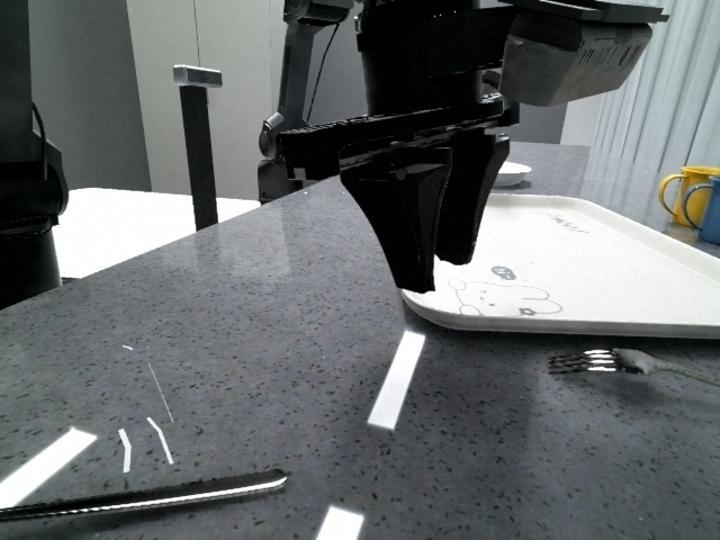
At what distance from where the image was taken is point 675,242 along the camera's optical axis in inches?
16.18

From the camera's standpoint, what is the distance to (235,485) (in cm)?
15.2

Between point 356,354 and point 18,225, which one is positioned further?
point 18,225

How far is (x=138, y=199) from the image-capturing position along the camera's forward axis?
1048mm

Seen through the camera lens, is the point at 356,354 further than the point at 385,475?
Yes

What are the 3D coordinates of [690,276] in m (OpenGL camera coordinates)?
(0.280, -0.005, -0.370)

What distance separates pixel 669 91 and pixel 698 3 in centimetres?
18.7

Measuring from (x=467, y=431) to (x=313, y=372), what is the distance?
80mm

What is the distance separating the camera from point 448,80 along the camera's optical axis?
19.0 centimetres

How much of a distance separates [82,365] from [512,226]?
0.43 m

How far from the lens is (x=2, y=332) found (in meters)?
0.25

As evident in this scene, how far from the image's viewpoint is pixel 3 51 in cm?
33.6

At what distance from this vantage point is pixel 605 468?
0.557 ft

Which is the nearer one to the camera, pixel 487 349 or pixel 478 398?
pixel 478 398

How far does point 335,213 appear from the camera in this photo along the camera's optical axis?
0.54m

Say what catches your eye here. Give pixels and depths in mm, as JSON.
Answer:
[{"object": "utensil", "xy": [640, 365], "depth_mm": 212}, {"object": "blue mug", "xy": [710, 232], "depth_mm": 466}]

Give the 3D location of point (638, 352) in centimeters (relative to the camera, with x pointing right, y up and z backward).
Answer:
(14.2, -4.2, -22.2)

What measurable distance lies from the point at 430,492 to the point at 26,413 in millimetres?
171
